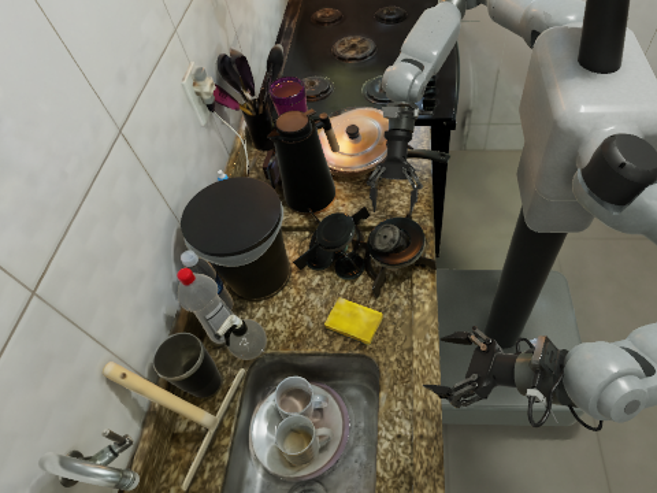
For my lab report, what is the width of the black bin at (216,230)?
(a) 211 millimeters
(b) 337 millimeters
(c) 537 millimeters
(d) 133 millimeters
Answer:
(a) 211 millimeters
Which sits further from the lens, the cream squeegee at (163,397) or the white mug at (288,401)?
(a) the cream squeegee
(b) the white mug
Answer:
(b) the white mug
Tell me how far it is between the black thermos jug at (312,181) and the wall plug adapter at (207,88).
(a) 323 millimeters
(b) 705 millimeters
Answer:
(a) 323 millimeters
